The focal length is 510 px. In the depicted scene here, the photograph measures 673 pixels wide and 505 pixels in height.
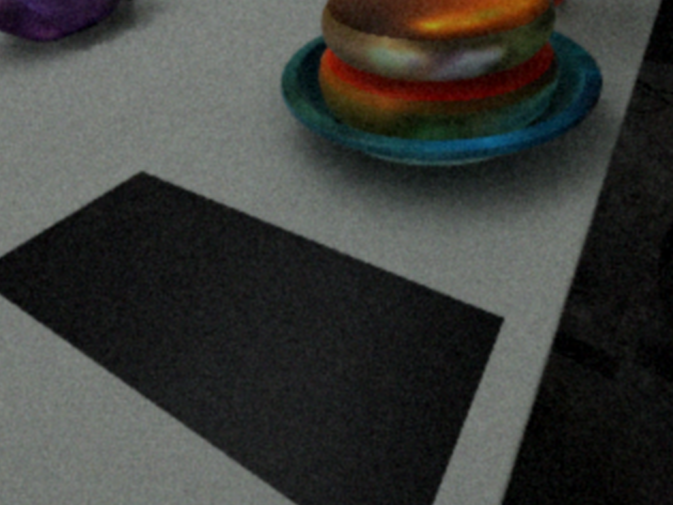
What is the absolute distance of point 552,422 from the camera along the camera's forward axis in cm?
94.0

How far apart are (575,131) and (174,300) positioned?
4.80 inches

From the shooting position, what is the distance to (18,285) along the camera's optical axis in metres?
0.119

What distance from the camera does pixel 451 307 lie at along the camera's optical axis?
0.354 feet

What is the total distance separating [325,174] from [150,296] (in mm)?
55

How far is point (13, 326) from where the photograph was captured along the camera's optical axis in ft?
0.366

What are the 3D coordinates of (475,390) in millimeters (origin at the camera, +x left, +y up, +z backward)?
(-24, -21, -96)

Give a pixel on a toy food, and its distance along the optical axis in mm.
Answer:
(421,39), 115 mm

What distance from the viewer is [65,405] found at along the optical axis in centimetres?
9.9

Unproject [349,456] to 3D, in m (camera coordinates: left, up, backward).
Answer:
(-0.002, -0.029, -0.090)

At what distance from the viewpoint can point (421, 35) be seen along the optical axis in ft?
0.377

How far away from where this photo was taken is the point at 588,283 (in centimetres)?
113.2

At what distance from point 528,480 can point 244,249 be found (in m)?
0.884

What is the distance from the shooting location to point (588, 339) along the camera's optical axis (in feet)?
3.417

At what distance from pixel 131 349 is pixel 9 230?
0.057 metres
